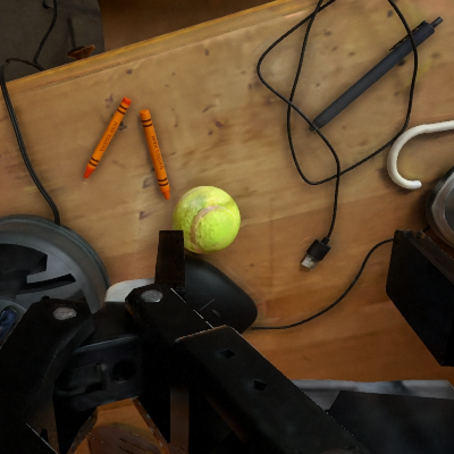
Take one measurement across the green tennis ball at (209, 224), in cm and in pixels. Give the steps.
True size ≈ 6.1 cm
Opposite edges: (188, 191), (225, 248)
Size in pixels = √((225 - 188)² + (248 - 191)²) = 68 px
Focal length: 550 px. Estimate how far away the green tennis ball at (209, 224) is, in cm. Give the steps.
Distance from the camera = focal length × true size / size in pixels = 550 × 6.1 / 68 = 49.3 cm
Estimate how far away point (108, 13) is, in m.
0.82
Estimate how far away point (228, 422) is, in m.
0.08
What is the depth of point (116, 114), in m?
0.51
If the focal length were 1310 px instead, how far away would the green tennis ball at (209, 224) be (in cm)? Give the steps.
Distance from the camera = focal length × true size / size in pixels = 1310 × 6.1 / 68 = 117.5 cm
